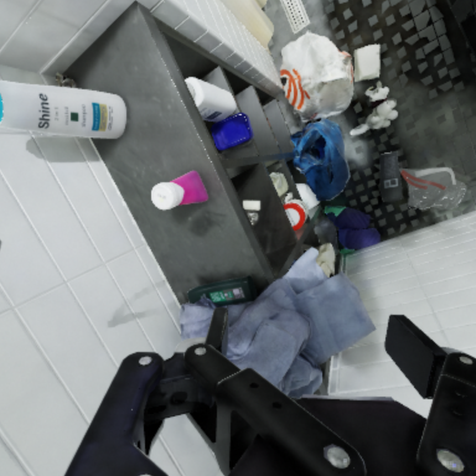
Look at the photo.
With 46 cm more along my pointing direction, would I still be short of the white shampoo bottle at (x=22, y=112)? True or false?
false

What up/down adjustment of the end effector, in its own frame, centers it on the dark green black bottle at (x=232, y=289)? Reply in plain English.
The up/down move of the end effector in its own frame that lines it up with the dark green black bottle at (x=232, y=289) is 12.2 cm down.

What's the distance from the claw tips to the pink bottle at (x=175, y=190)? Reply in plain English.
31.5 cm from the fingertips.

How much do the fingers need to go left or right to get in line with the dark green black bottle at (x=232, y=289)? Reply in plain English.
I'd say 6.2 cm to the left.

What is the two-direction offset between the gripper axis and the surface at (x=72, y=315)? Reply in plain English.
Aligning the claw with the surface at (x=72, y=315) in the tool frame takes 28.7 cm to the left and 11.8 cm down.

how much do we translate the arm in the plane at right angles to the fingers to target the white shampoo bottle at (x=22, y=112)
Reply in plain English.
Shift 31.2 cm to the left and 15.4 cm up.

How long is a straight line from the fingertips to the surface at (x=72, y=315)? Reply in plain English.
roughly 38.6 cm

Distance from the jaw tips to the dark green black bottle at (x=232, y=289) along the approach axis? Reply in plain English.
33.7 cm or so.

